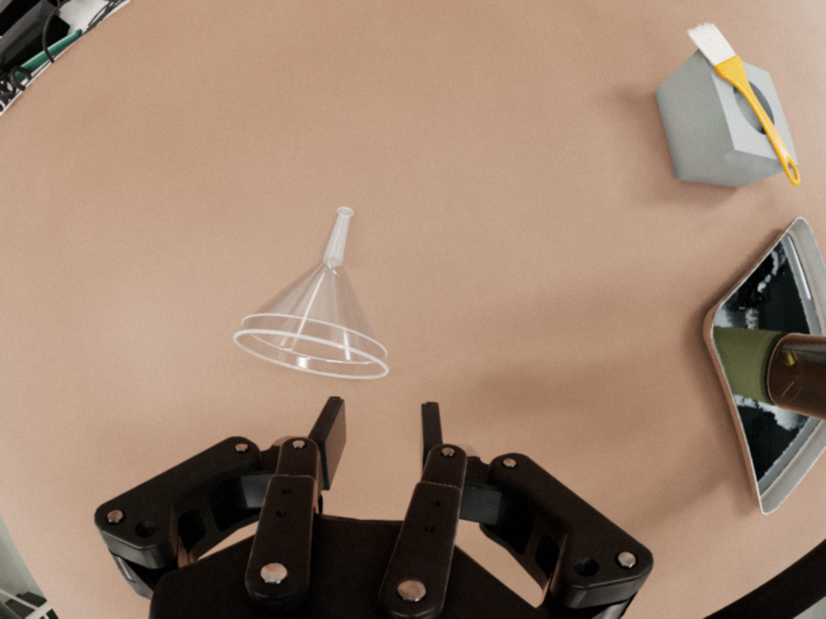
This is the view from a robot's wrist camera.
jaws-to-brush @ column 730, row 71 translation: right by 10 in, up by 9 in and forward by 3 in
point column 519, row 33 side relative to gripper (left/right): right
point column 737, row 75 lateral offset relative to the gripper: right by 10 in
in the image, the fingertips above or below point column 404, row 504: above
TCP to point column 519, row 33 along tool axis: 7 in
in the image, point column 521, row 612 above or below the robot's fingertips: below
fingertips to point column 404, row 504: right by 0 in, down by 5 in and forward by 4 in
